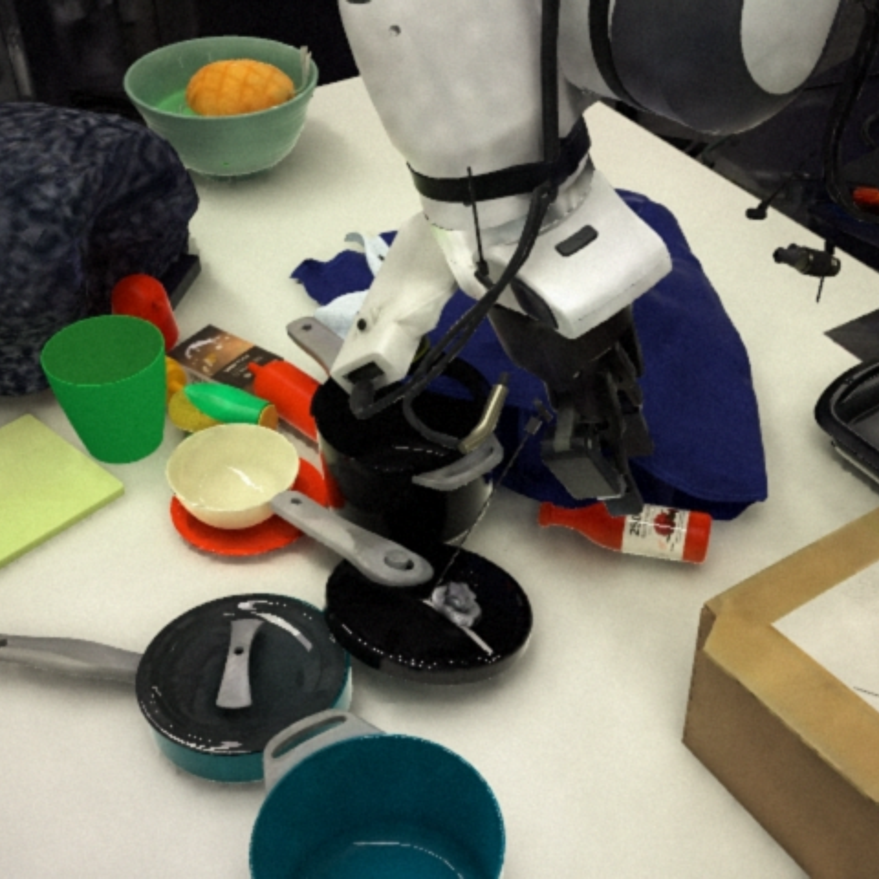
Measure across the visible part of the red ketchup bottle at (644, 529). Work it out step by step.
True span ≈ 10.9 cm
Edge pixels: (538, 513), (708, 539)
Apparent span = √((708 - 538)² + (539 - 513)²) = 172 px
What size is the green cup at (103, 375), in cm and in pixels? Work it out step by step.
True span ≈ 9.8 cm
Edge pixels: (103, 314), (103, 461)
Apparent span = 461 - 314 = 147 px
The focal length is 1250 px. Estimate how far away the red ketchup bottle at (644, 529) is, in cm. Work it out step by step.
Depth = focal length × true span / apparent span = 1250 × 10.9 / 172 = 79.2 cm
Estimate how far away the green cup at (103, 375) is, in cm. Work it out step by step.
Depth = focal length × true span / apparent span = 1250 × 9.8 / 147 = 83.3 cm
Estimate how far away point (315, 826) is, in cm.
61.4
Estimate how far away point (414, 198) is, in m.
1.13
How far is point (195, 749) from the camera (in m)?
0.64
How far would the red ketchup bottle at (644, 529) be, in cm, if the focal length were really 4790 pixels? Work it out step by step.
Depth = focal length × true span / apparent span = 4790 × 10.9 / 172 = 303.6 cm
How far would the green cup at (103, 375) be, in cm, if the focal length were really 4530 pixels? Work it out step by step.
Depth = focal length × true span / apparent span = 4530 × 9.8 / 147 = 302.0 cm
